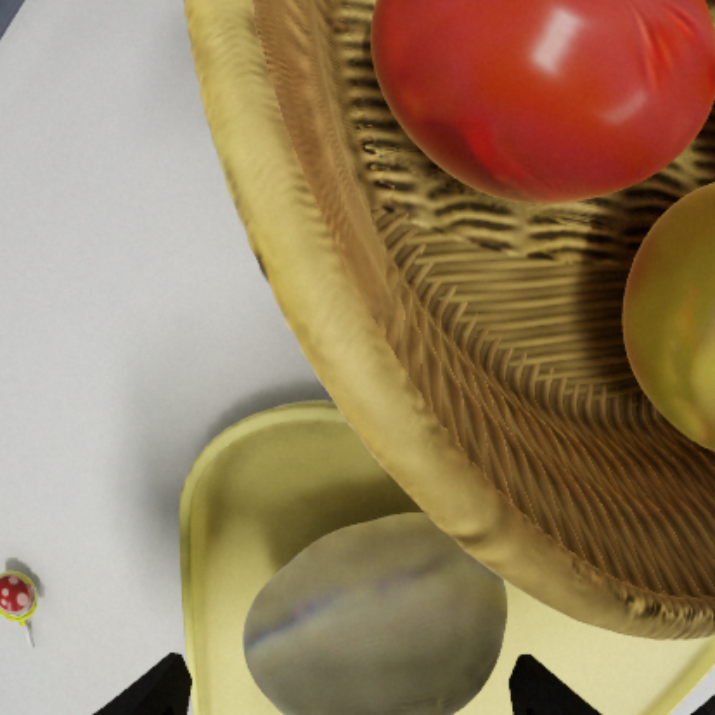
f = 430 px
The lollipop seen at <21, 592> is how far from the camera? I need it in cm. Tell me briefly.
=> Roughly 13.8 cm from the viewpoint.
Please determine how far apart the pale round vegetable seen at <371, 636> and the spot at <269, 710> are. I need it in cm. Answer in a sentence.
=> That's roughly 16.3 cm.
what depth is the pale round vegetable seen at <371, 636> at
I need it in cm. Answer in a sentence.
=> That's 7.6 cm.
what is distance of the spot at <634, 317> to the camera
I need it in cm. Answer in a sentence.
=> The depth is 8.6 cm.
